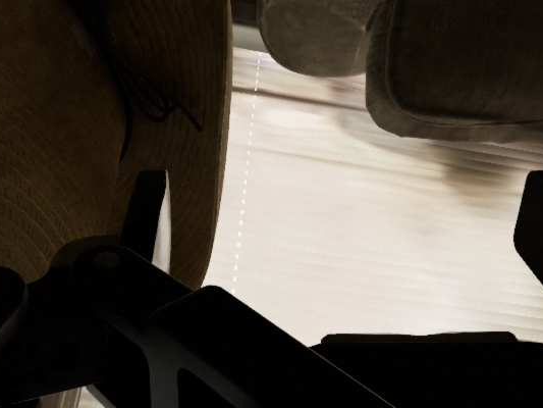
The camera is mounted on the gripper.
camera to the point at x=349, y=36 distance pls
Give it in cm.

Approximately 93.3cm.

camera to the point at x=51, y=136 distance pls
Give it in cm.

Approximately 22.9cm.

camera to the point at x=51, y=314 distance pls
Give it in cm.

Approximately 10.6cm.

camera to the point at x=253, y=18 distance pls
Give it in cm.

Approximately 125.2cm.

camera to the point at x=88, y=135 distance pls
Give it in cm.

Approximately 25.3cm.

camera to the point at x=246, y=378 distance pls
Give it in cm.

Approximately 8.1cm.

